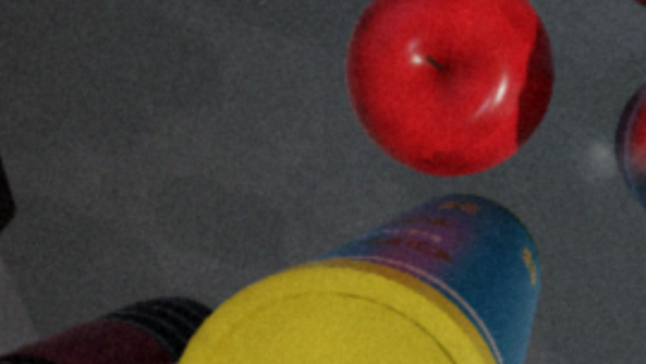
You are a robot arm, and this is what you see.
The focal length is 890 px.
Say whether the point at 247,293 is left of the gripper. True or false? true
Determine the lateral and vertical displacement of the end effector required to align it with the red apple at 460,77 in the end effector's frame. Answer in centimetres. 0.6 centimetres right, then 6.8 centimetres down
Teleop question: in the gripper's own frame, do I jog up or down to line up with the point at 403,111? down
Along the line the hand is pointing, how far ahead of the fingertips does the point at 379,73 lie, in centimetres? 20.3 centimetres
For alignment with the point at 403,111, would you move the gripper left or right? left
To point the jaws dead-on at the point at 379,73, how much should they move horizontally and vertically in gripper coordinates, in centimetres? 2.1 centimetres left, then 6.7 centimetres down
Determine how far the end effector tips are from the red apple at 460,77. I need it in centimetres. 21.2 centimetres
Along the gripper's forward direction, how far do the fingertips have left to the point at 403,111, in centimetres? 19.7 centimetres
